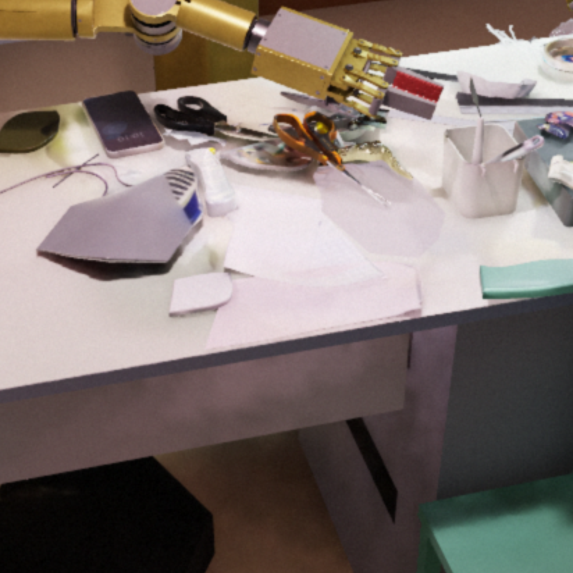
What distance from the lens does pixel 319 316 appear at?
126.9cm

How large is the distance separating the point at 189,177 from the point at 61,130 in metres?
0.256

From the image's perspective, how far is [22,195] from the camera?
146.4 centimetres

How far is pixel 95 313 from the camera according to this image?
1.272m

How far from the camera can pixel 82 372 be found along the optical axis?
119.5 centimetres

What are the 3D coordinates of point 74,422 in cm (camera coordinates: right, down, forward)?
(-24.7, 15.8, 133.9)

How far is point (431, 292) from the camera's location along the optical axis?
1.307 meters

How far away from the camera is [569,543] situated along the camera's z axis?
1.429m

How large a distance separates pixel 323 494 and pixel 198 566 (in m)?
0.295

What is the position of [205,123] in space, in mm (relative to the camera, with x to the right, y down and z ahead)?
(-113, -227, 1584)

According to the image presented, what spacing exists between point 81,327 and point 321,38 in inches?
17.36

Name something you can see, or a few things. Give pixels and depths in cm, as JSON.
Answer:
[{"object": "paper sheets", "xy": [281, 245], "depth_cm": 137.6}, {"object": "pale pink paper sheet", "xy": [288, 309], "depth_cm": 127.9}, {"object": "small pale flat block", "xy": [195, 288], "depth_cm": 129.4}]

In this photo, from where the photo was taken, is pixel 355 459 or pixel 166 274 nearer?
pixel 166 274

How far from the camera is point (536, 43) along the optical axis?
71.33 inches

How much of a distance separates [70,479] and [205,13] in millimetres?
890

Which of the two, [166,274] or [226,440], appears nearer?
[166,274]

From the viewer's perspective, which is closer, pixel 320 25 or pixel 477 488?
pixel 320 25

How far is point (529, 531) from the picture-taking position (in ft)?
4.727
